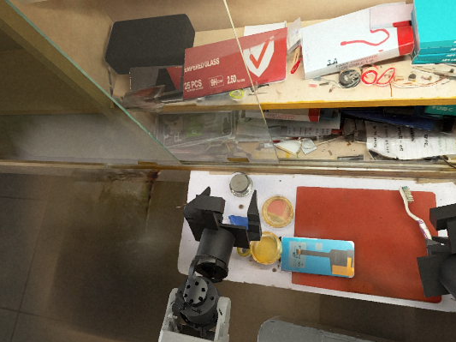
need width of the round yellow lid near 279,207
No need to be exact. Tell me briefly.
Looks like 0.07 metres.
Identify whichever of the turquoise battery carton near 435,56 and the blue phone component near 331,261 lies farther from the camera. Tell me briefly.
My answer is the blue phone component.
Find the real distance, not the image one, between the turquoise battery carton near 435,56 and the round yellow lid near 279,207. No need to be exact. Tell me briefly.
Somewhere around 0.38 metres.
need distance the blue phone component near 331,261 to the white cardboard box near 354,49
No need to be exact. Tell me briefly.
It's about 0.38 metres.
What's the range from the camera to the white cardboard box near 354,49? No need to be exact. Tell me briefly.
About 0.51 metres from the camera.
